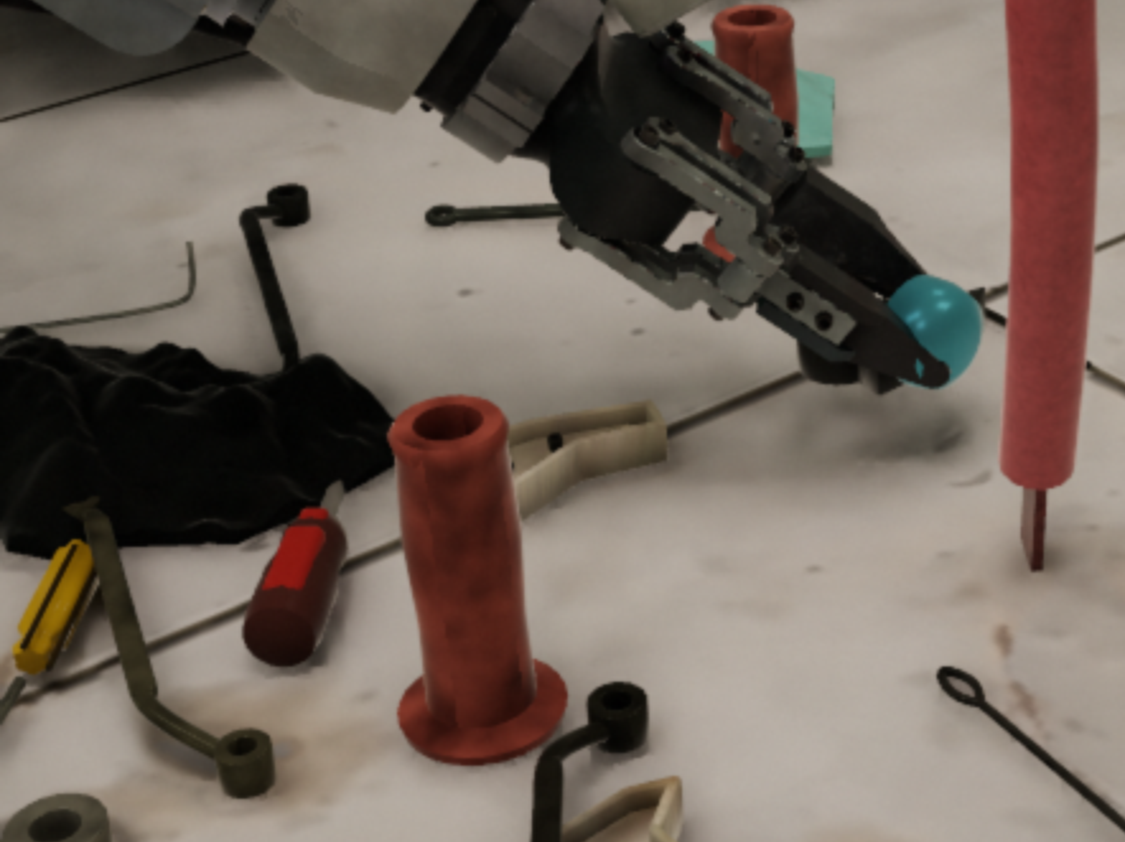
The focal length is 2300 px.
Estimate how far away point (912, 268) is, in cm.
69.4
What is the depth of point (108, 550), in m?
0.628
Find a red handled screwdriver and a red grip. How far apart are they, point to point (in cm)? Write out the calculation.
Red handled screwdriver: pixel (306, 593), depth ≈ 60.4 cm
Red grip: pixel (431, 441), depth ≈ 53.8 cm
Offset in the image plane ≈ 6.2 cm
Depth offset = 60.4 - 53.8 = 6.6 cm
Total distance = sqrt(offset in the image plane^2 + depth offset^2) = sqrt(6.2^2 + 6.6^2) = 9.1 cm
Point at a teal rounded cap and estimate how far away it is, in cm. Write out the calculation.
Position in the image: (943, 301)
Opposite edges: (920, 274), (974, 357)
Size in the image = sqrt((974 - 920)^2 + (357 - 274)^2) = 99 px
Real size ≈ 2.9 cm
Distance = focal length * real size / size in the image = 2300 * 2.9 / 99 = 67.4 cm
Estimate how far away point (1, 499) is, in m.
0.672
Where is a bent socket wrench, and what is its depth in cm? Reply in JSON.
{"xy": [240, 761], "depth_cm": 55.4}
